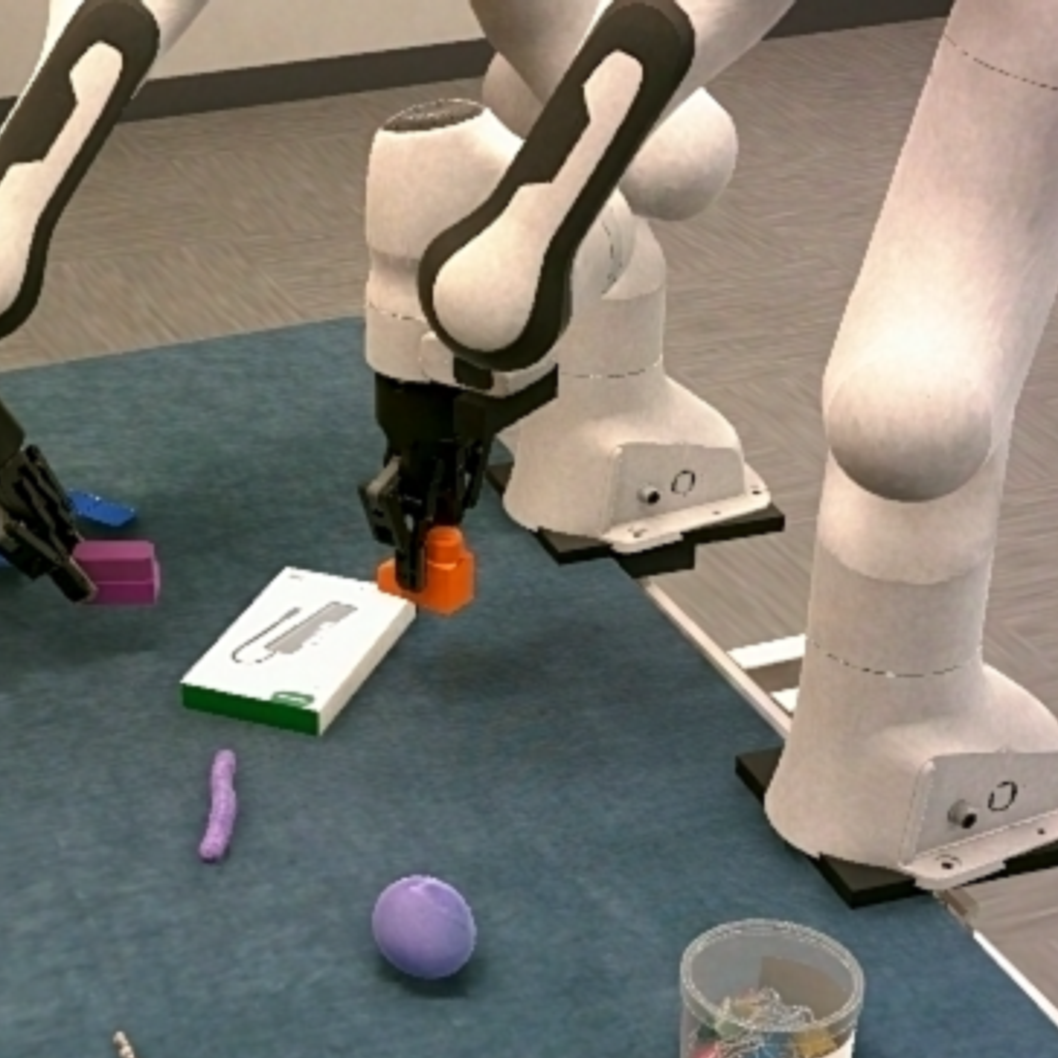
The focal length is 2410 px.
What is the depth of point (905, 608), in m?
1.491
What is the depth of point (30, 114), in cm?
159.0
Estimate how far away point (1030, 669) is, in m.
3.257
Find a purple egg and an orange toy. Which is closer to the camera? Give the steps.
Purple egg: pixel (425, 934), depth ≈ 146.3 cm
Orange toy: pixel (446, 591), depth ≈ 172.7 cm
Comparison: 146.3 < 172.7
Closer: purple egg
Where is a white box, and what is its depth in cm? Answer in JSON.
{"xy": [306, 646], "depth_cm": 181.6}
